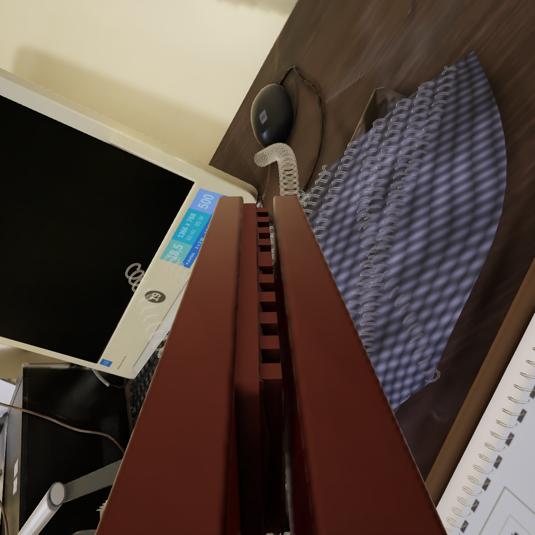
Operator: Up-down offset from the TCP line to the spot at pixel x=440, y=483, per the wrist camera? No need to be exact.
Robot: Down by 20 cm.
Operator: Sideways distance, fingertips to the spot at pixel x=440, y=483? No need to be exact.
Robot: Right by 11 cm.
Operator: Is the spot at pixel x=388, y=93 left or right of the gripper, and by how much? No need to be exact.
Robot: Right by 11 cm.
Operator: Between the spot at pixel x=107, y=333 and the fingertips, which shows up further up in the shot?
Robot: The fingertips.
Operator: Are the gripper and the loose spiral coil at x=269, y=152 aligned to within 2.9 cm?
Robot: No.
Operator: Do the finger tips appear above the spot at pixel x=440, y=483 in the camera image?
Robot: Yes.
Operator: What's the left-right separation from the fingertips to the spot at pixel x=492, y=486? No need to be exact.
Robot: Right by 12 cm.
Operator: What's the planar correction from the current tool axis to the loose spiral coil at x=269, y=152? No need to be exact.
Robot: Right by 1 cm; down by 7 cm.
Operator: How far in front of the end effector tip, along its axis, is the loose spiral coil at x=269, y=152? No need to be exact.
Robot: Approx. 34 cm.
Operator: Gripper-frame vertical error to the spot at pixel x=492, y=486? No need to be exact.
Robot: Down by 18 cm.
